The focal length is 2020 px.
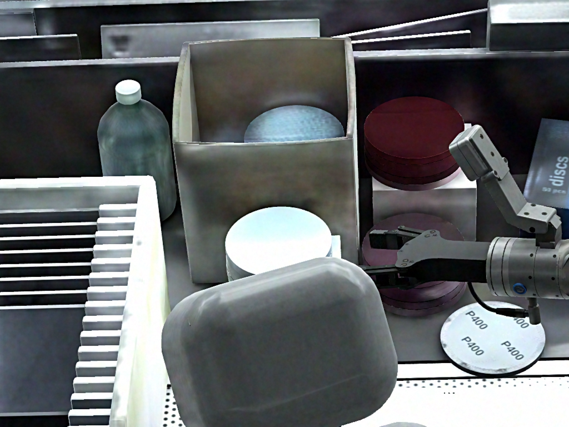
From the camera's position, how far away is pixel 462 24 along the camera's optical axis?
8.409ft

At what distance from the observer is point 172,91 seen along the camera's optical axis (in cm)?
254.6

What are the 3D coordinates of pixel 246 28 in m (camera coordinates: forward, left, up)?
(2.623, 0.049, 0.240)

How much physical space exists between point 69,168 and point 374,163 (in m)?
0.42

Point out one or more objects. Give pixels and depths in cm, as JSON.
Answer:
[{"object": "white slotted rack", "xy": [137, 266], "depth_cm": 215.7}]

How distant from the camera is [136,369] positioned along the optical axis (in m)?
2.07

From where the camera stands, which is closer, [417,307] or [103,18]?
[417,307]

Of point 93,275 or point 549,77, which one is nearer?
point 93,275

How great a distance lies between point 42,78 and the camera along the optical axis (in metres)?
2.54

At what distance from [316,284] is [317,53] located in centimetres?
111.9

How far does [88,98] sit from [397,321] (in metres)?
0.49

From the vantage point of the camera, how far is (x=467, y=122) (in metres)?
2.57

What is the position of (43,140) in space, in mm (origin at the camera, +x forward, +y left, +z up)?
(2601, 310, 94)

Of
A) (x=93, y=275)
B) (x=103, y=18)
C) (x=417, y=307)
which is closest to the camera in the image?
(x=93, y=275)

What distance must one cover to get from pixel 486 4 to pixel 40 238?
27.97 inches

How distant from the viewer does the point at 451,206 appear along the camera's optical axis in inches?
98.01

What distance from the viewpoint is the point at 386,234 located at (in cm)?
205.6

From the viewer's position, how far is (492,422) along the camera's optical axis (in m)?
2.17
